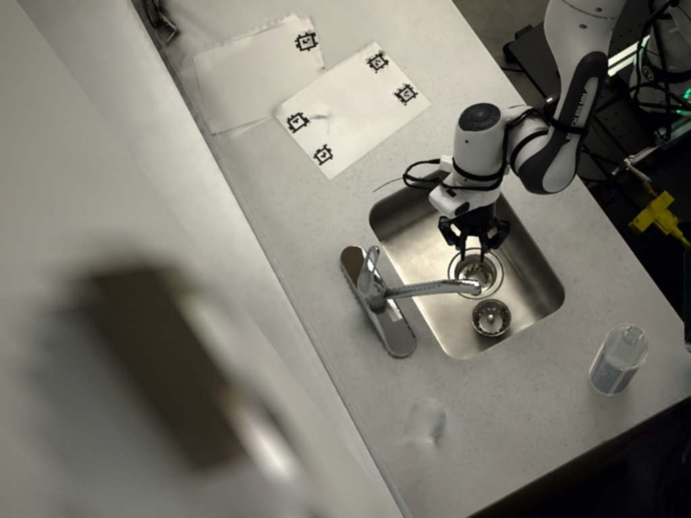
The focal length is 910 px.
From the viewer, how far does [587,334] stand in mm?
1724

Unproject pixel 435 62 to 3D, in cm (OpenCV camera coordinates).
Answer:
(19.6, -42.8, 198.4)

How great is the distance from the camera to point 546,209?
182.6 centimetres

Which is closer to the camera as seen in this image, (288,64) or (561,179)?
(561,179)

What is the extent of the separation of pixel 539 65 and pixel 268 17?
0.634 metres

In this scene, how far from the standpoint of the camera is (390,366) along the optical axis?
1750 millimetres

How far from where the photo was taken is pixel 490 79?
195.1cm

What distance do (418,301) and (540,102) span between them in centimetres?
118.7

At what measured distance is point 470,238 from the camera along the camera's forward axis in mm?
1986

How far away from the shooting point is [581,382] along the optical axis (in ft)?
5.552

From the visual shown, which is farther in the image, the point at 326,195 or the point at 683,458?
the point at 683,458

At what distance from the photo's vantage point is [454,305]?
1.935 m

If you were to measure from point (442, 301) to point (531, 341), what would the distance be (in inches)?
10.43

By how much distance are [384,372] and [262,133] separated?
1.963ft

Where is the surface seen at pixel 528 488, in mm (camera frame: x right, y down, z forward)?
(364, 459, 1819)

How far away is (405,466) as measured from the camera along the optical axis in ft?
5.505

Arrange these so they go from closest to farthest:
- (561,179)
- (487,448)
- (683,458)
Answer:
1. (561,179)
2. (487,448)
3. (683,458)
